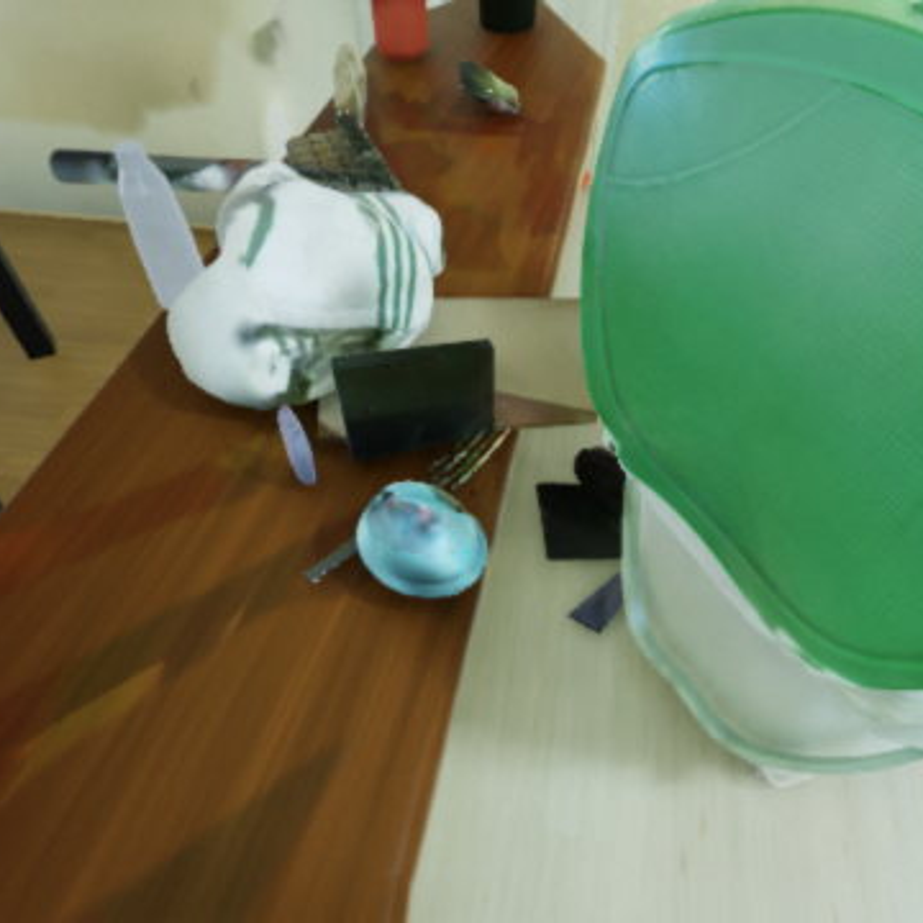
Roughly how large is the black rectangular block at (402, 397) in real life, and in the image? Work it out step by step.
Actual span ≈ 9.7 cm
Opposite edges: (341, 410), (494, 379)
Span in the image = √((494 - 341)² + (410 - 379)²) = 156 px
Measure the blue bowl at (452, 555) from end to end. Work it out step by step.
Actual span ≈ 7.1 cm
Opposite edges: (374, 496), (466, 588)
Span in the image = √((466 - 374)² + (588 - 496)²) = 130 px
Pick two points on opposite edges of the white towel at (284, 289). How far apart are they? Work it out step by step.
Actual span ≈ 15.5 cm
Opposite edges: (205, 270), (427, 324)
Span in the image = √((427 - 205)² + (324 - 270)²) = 228 px
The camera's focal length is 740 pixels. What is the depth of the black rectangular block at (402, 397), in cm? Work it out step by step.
Distance = focal length × actual span / span in the image = 740 × 9.7 / 156 = 46.0 cm
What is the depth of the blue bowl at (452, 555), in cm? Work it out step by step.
Distance = focal length × actual span / span in the image = 740 × 7.1 / 130 = 40.4 cm
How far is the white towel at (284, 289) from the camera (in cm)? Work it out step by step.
Distance = focal length × actual span / span in the image = 740 × 15.5 / 228 = 50.3 cm
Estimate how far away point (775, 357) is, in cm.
28.2
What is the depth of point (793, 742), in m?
0.431
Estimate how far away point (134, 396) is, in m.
0.540
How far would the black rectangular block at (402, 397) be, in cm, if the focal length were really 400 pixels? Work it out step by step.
Distance = focal length × actual span / span in the image = 400 × 9.7 / 156 = 24.9 cm
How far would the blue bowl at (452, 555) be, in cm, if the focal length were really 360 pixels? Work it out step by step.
Distance = focal length × actual span / span in the image = 360 × 7.1 / 130 = 19.7 cm
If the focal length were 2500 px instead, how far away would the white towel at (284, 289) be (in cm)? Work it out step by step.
Distance = focal length × actual span / span in the image = 2500 × 15.5 / 228 = 170.0 cm
